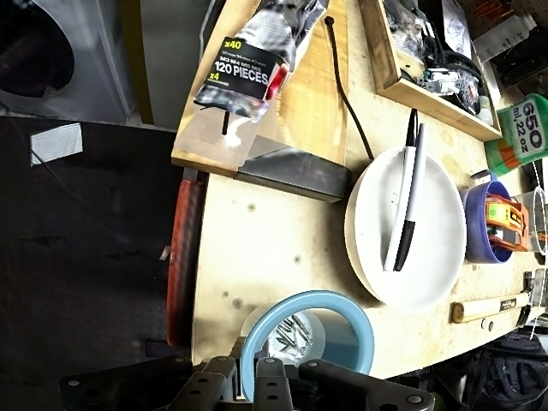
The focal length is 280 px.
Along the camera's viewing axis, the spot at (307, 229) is 23 centimeters out.
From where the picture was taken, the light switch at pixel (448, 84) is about 27 centimeters away.
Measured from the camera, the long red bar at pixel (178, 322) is 21 centimeters away.
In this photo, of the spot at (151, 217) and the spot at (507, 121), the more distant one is the spot at (151, 217).
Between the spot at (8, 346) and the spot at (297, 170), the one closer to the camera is the spot at (297, 170).
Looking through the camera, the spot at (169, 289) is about 21 centimeters away.
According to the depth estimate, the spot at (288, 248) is 22 centimeters from the camera.
